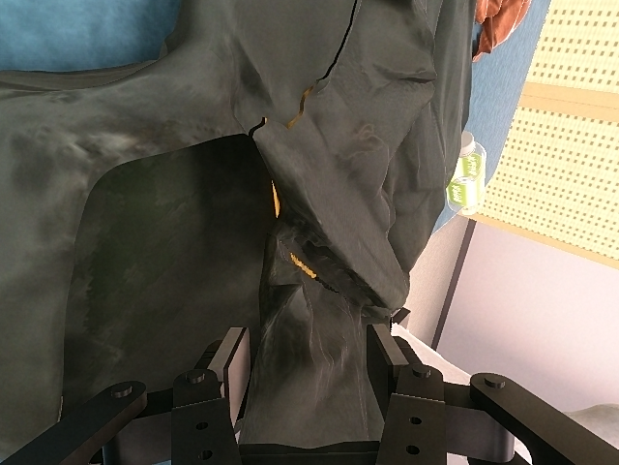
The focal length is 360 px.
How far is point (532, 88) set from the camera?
1018 mm

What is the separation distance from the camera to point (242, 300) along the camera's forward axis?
0.292 metres

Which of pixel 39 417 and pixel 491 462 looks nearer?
pixel 491 462

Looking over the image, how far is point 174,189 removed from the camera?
0.205 meters

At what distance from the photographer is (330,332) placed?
0.232 meters

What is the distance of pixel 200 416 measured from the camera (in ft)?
0.261

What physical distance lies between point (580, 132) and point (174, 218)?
3.838 feet

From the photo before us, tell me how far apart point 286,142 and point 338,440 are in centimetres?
15.7

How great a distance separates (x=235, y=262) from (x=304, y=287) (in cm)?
10.6

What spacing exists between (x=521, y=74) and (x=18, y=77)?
2.638ft

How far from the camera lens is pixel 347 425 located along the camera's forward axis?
0.672 ft

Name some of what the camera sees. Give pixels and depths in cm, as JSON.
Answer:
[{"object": "clear plastic bottle", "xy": [467, 175], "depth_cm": 50.0}]

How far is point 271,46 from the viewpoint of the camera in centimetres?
16.7

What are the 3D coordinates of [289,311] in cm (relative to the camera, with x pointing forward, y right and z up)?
(15.9, -0.9, -3.4)

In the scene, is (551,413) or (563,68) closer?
(551,413)

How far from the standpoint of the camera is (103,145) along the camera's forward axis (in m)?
0.127

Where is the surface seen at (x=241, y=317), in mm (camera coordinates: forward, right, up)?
(299, -56, -69)

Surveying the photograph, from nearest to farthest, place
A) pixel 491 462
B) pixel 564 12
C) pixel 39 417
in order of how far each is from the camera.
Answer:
pixel 491 462
pixel 39 417
pixel 564 12
